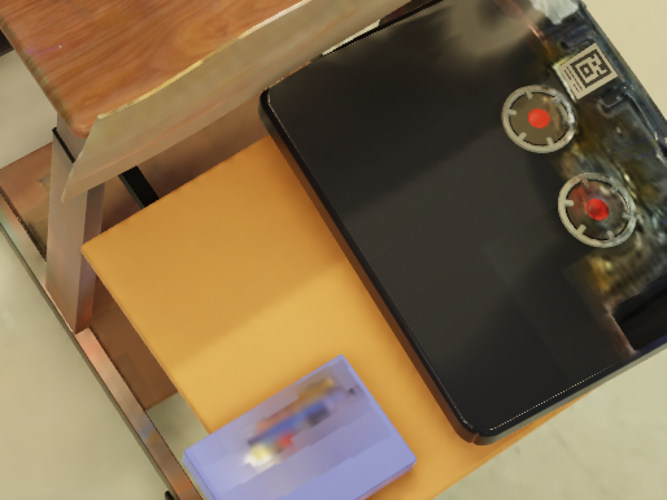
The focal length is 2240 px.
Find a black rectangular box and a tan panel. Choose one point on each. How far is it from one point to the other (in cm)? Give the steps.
Black rectangular box: at (449, 139), depth ≈ 249.5 cm
Tan panel: at (330, 18), depth ≈ 242.1 cm
Difference across the image ≈ 19.3 cm
Depth difference = 249.5 - 242.1 = 7.4 cm
Distance = sqrt(difference across the image^2 + depth difference^2) = sqrt(19.3^2 + 7.4^2) = 20.7 cm
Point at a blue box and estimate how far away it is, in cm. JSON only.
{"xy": [325, 443], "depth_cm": 233.2}
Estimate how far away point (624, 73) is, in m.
2.56
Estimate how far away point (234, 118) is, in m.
3.16
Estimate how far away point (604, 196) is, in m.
2.47
